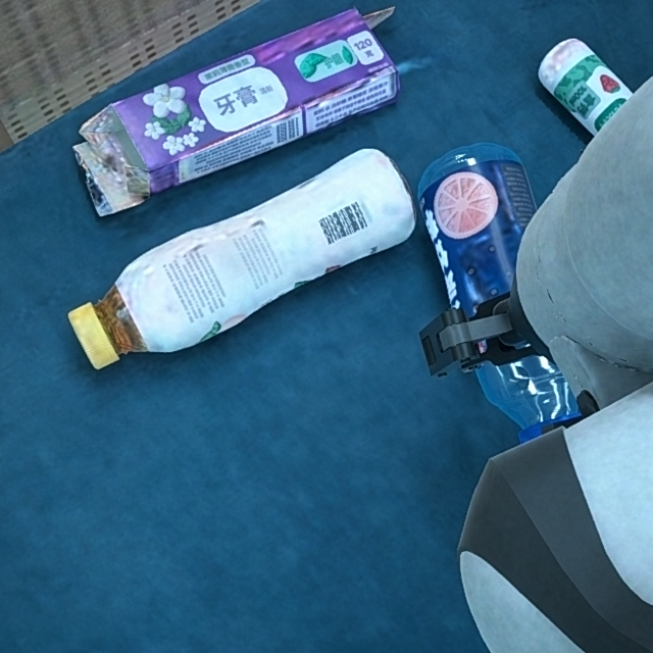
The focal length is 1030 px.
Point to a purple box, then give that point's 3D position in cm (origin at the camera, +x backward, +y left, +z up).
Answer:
[218, 124], at (-67.9, 7.1, 13.3)

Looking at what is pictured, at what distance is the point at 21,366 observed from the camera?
0.656 metres

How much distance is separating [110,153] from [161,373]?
0.536 ft

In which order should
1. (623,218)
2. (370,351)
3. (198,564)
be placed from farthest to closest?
1. (370,351)
2. (198,564)
3. (623,218)

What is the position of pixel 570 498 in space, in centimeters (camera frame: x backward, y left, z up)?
(-28.6, -6.8, -4.8)

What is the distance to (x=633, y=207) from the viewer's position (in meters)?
0.288

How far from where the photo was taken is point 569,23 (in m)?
0.747

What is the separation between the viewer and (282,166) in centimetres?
70.6

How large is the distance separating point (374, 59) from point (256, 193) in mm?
122

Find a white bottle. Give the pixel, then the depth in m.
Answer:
(362, 205), 0.628 m

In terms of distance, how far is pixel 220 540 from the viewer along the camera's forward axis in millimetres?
617

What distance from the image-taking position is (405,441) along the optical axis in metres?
0.638

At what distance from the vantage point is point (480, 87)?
2.390 feet

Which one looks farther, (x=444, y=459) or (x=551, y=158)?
(x=551, y=158)

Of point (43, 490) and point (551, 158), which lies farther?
point (551, 158)

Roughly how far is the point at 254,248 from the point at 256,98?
0.410 feet

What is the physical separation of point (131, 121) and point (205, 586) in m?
0.303

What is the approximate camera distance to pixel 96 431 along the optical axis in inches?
25.23

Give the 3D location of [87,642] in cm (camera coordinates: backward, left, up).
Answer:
(-59.6, 13.9, -18.4)
